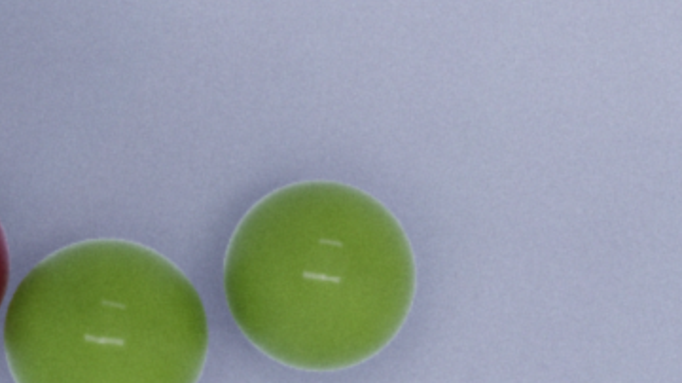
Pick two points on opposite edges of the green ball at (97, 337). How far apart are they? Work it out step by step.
Actual size ≈ 3.4 cm
Endpoints: (3, 337), (207, 337)
Size in the image = 207 - 3 = 204 px
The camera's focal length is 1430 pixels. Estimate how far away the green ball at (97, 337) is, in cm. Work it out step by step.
Depth = focal length · actual size / size in the image = 1430 · 3.4 / 204 = 23.8 cm
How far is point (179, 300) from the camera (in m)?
0.245
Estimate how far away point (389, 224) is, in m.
0.253
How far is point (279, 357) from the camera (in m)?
0.253
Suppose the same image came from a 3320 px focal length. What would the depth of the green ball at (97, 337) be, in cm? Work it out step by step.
Depth = focal length · actual size / size in the image = 3320 · 3.4 / 204 = 55.3 cm
